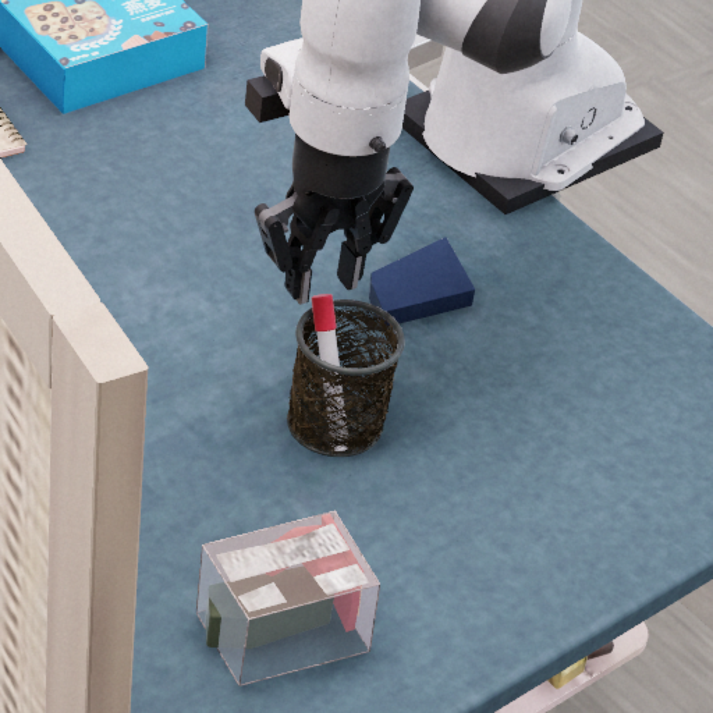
Measured in 3D, the distance from the black mesh pen holder at (364, 435) to the clear plastic box at (251, 589) is 26cm.
The real-world distance between the surface at (163, 7) and the surface at (359, 398) is approximately 52cm.
The distance from the camera to the clear plastic box at (251, 589) is 193cm.
The estimated distance from the surface at (148, 7) to the surface at (536, 6) is 67cm.
In camera coordinates, the black mesh pen holder at (364, 435) has a depth of 214cm.
In the real scene, the surface at (639, 234) and the surface at (50, 98) are separated by 134cm, point to point.
